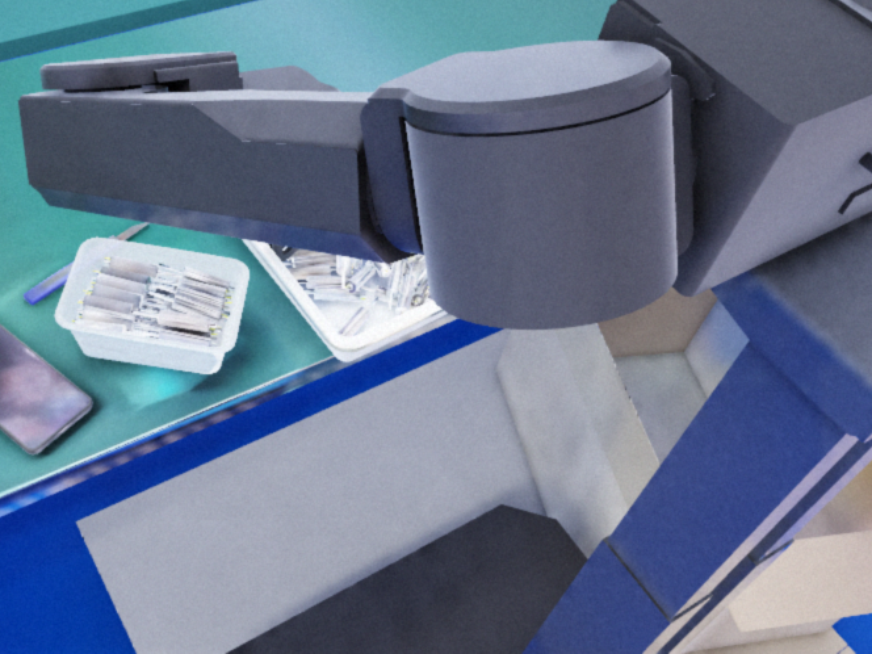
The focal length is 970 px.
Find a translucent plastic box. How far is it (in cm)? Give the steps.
Pixel: (142, 286)
Edges: (63, 291), (240, 319)
Apparent size = √((240 - 63)² + (319 - 291)²) = 179 px
Actual size ≈ 17.8 cm
Depth = focal length × actual size / apparent size = 970 × 17.8 / 179 = 96.5 cm
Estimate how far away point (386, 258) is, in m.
0.51
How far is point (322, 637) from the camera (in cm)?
133.5
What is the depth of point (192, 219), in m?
0.60
